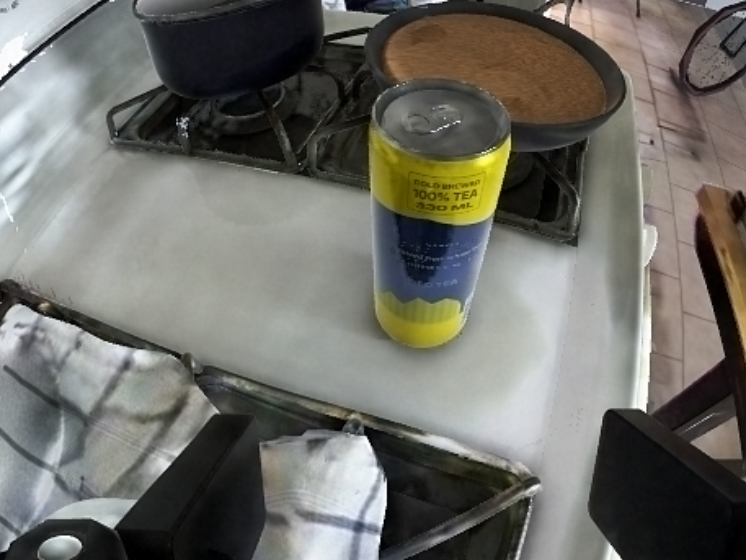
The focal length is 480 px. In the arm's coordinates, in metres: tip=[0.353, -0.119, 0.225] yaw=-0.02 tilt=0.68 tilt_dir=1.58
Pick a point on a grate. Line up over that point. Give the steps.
Grate: at (417, 547)
Where the gripper would land: (399, 536)
Gap right in the image ≈ 0.006 m
Gap up in the image ≈ -0.010 m
Image right, in the arm's axes = (cos(yaw), sin(yaw)) = (cos(-0.02), sin(-0.02)) = (1.000, -0.020)
Image up, in the arm's axes = (-sin(yaw), cos(yaw)) = (0.020, 1.000)
Move = gap right · image right + gap up · image up = 0.006 · (1.000, -0.020) + (-0.010) · (0.020, 1.000) = (0.006, -0.010) m
New position = tip + move = (0.353, -0.119) + (0.006, -0.010) = (0.359, -0.129) m
Length of the move = √(0.006² + (-0.010)²) = 0.012 m
Lined up already (within 0.02 m)? 0.012 < 0.02, so yes
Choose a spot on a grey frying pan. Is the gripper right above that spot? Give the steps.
Grey frying pan: at (614, 88)
Where the gripper would land: (399, 536)
Gap right in the image ≈ 0.177 m
Gap up in the image ≈ 0.295 m
Image right, in the arm's axes = (cos(yaw), sin(yaw)) = (cos(-0.02), sin(-0.02)) = (1.000, -0.020)
Image up, in the arm's axes = (-sin(yaw), cos(yaw)) = (0.020, 1.000)
Move = gap right · image right + gap up · image up = 0.177 · (1.000, -0.020) + 0.295 · (0.020, 1.000) = (0.183, 0.291) m
New position = tip + move = (0.353, -0.119) + (0.183, 0.291) = (0.536, 0.172) m
Length of the move = √(0.183² + 0.291²) = 0.344 m
Lined up (within 0.02 m)? 0.344 ≥ 0.02, so no
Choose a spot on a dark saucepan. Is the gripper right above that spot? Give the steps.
Dark saucepan: at (297, 18)
Where the gripper would land: (399, 536)
Gap right in the image ≈ -0.072 m
Gap up in the image ≈ 0.353 m
Image right, in the arm's axes = (cos(yaw), sin(yaw)) = (cos(-0.02), sin(-0.02)) = (1.000, -0.020)
Image up, in the arm's axes = (-sin(yaw), cos(yaw)) = (0.020, 1.000)
Move = gap right · image right + gap up · image up = -0.072 · (1.000, -0.020) + 0.353 · (0.020, 1.000) = (-0.065, 0.354) m
New position = tip + move = (0.353, -0.119) + (-0.065, 0.354) = (0.288, 0.235) m
Length of the move = √((-0.065)² + 0.354²) = 0.360 m
Lined up (within 0.02 m)? 0.360 ≥ 0.02, so no
